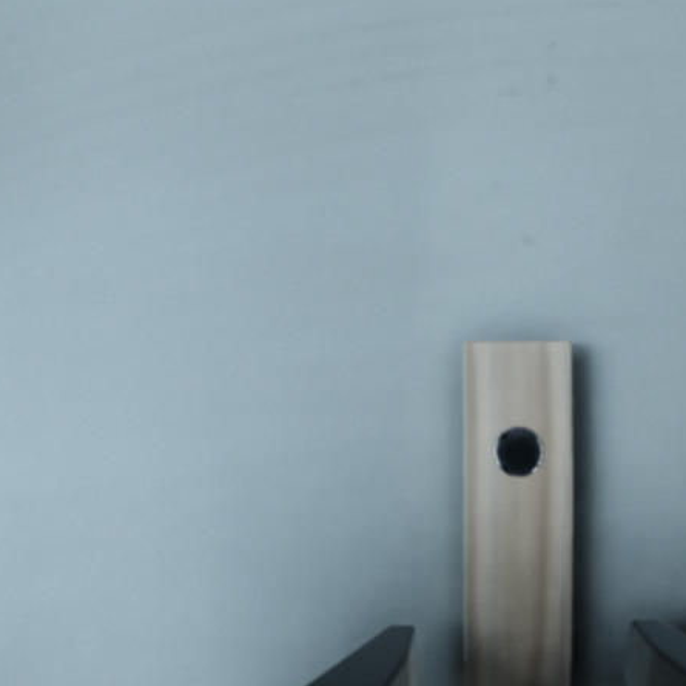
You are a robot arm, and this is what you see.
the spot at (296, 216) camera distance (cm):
12.8
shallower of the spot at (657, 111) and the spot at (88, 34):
spot at (657, 111)
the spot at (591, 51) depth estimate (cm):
12.4
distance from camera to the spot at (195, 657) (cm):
11.9
